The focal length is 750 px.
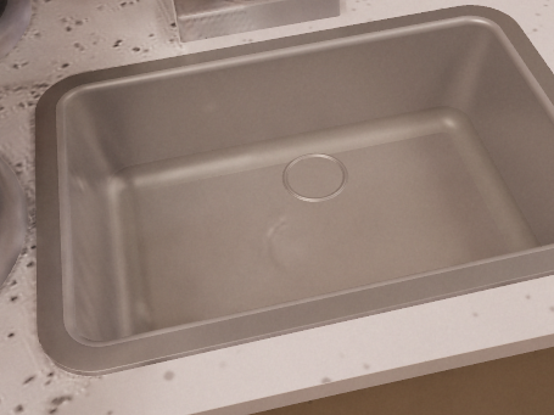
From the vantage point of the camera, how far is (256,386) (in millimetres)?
289

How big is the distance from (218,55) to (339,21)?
0.243ft

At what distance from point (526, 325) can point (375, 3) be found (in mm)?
224

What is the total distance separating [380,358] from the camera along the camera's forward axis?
0.293 metres

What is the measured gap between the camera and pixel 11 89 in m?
0.410

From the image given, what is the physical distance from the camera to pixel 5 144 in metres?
0.383

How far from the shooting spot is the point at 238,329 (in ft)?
0.992

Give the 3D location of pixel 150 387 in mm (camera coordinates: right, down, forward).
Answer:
(-49, 69, 291)

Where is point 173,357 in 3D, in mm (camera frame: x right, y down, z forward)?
(-41, 59, 297)

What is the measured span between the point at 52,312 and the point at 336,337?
0.385ft

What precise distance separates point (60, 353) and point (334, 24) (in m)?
0.240

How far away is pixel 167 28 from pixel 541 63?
20.9 centimetres

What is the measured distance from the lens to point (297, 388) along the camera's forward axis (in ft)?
0.942

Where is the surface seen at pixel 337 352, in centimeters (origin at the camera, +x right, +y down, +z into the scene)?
(2.4, 5.7, 29.6)

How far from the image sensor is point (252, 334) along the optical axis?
0.301m

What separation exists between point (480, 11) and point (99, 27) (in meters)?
0.220

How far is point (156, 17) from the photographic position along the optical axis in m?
0.445

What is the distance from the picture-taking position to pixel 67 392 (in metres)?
0.292
